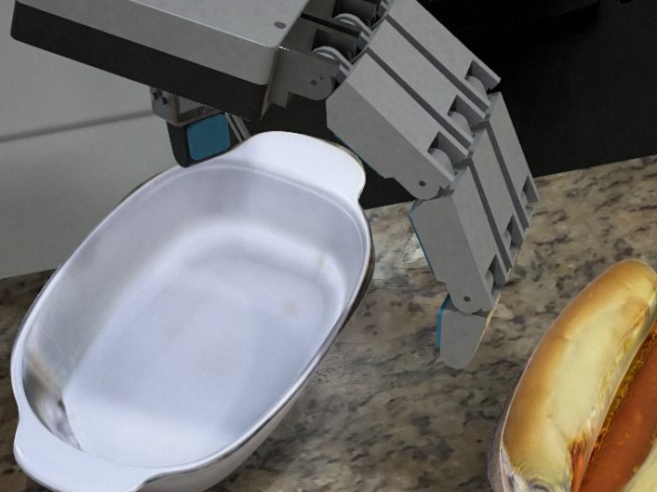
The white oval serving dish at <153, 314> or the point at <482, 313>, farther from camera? The white oval serving dish at <153, 314>.
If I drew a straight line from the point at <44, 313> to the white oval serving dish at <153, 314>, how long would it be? 75 mm.
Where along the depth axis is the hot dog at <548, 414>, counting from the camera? 1074 mm.
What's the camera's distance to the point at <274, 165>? 1208 mm.
